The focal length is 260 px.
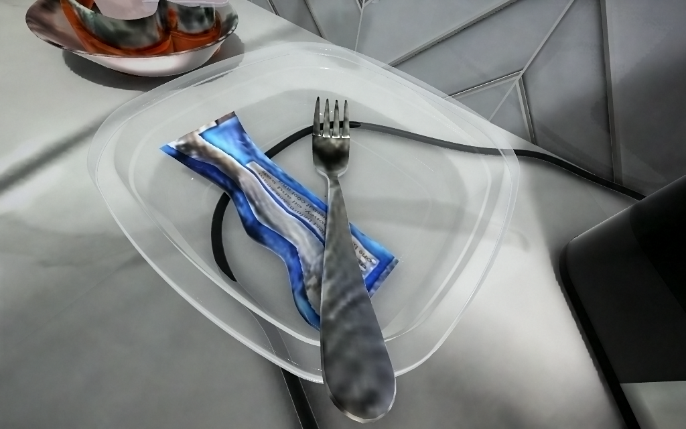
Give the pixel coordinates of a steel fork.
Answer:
(354, 383)

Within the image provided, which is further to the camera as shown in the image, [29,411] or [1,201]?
[1,201]

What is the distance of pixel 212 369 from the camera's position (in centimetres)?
10.5

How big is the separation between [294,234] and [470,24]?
0.211 meters

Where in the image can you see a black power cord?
[638,197]

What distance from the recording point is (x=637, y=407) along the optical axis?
4.30 inches

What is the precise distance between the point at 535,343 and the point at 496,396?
3.6cm

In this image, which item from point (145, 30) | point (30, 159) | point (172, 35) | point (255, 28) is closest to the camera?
point (30, 159)

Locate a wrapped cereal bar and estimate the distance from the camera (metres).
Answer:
[299,222], 0.132 metres

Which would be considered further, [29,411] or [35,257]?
[35,257]

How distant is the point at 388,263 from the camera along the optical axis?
0.437ft

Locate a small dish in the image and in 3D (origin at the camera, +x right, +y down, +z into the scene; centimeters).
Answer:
(62, 33), at (-19.7, -12.7, 18.6)

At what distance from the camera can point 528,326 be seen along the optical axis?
13.4cm

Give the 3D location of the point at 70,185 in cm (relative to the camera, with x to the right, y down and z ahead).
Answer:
(-14.6, -1.6, 14.2)

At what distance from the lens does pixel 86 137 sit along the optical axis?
16.2cm

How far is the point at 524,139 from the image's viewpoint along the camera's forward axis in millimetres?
230

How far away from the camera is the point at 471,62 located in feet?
0.715

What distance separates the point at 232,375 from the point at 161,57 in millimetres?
190

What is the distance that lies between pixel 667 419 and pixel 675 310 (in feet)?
0.135

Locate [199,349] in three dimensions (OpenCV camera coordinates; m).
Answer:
(-0.059, 0.055, 0.108)

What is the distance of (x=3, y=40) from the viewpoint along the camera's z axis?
203 mm
